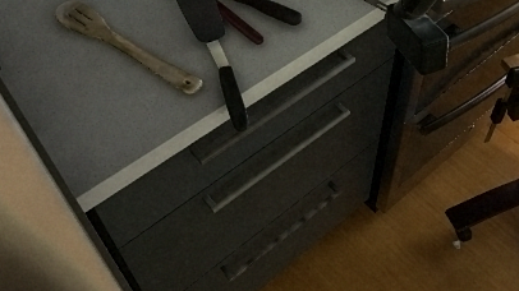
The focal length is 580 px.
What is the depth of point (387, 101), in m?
1.375
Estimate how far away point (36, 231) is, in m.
0.436
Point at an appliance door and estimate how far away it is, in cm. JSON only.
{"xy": [478, 95], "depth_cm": 148.8}
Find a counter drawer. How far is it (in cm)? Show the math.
Position in the image: (356, 109)
Edge pixels: (134, 279), (384, 109)
Size in the image = √((384 − 134)² + (279 − 109)²) = 302 px
Physical size ≈ 65.5 cm
Depth = focal length × physical size / size in the image = 580 × 65.5 / 302 = 125.8 cm
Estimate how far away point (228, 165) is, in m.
1.025
